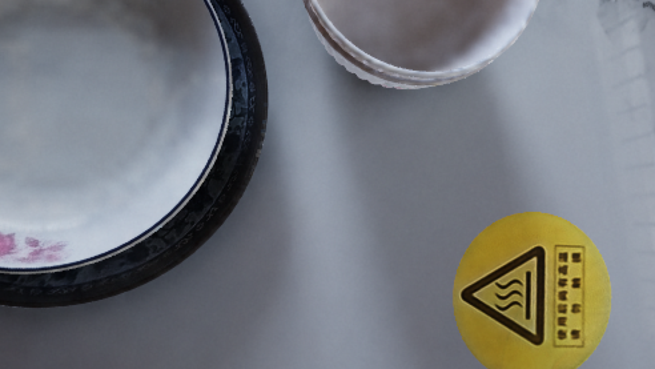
- the white plate near x=1, y=103 camera depth (meters): 0.302
- pixel x=215, y=229 camera depth (meters): 0.294
- depth of pixel x=155, y=79 (meters): 0.309
- distance camera to pixel x=196, y=359 (meters): 0.319
